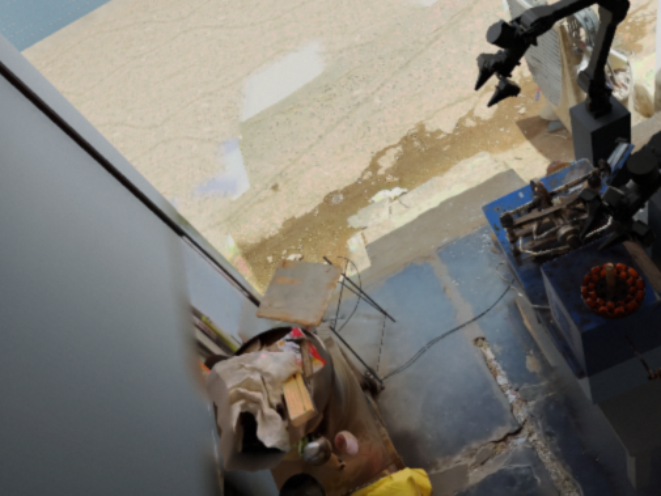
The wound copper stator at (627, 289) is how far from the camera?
125 cm
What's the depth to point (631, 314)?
123 cm
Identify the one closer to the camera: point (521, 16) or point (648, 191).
point (648, 191)
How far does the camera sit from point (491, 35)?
161 cm
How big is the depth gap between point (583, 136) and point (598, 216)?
66 cm
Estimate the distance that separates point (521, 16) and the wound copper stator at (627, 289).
84 cm
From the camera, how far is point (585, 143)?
198 cm
